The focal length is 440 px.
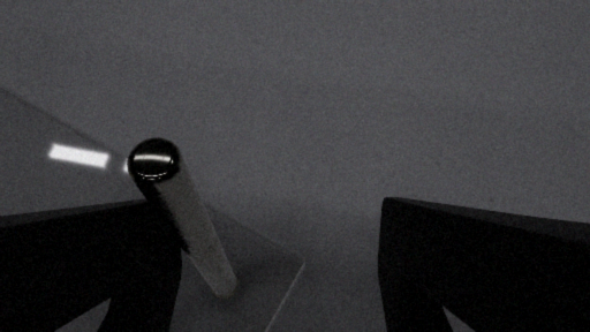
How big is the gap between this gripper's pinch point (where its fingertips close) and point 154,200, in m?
0.028

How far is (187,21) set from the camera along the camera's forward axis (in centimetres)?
15.0

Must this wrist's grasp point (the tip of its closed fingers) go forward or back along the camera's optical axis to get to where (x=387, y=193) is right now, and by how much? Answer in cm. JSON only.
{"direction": "forward", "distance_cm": 4.8}

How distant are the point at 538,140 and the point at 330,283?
0.076 metres

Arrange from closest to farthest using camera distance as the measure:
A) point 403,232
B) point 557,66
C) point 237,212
point 403,232 → point 237,212 → point 557,66

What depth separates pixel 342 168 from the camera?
125 millimetres

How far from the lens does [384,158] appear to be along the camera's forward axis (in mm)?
127

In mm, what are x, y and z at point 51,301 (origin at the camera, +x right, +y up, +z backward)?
(-21, -11, -37)

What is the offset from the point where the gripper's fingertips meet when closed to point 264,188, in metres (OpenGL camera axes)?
(-0.006, 0.005, -0.048)

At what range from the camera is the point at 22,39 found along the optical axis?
14.6 cm

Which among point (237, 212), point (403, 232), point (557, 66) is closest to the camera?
point (403, 232)

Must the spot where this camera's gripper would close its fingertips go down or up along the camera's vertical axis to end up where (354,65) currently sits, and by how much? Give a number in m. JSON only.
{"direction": "up", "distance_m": 0.044}

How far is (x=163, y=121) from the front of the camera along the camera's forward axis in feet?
0.433

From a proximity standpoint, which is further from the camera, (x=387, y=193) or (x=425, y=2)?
(x=425, y=2)

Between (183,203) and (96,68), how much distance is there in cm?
10.6

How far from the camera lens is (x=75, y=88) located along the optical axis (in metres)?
0.137

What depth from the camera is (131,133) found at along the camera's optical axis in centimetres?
13.0

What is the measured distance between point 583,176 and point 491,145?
1.03 inches

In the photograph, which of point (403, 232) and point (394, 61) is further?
point (394, 61)

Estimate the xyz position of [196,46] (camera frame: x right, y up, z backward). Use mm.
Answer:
(-33, 39, -145)

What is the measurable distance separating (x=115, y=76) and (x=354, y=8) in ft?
0.273

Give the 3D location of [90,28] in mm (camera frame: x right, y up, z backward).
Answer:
(-69, 47, -149)

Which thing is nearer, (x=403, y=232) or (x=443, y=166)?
(x=403, y=232)

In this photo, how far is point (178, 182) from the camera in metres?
0.050

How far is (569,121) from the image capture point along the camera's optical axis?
133 millimetres

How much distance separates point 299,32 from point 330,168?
0.052 metres

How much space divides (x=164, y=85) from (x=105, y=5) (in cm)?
4.3
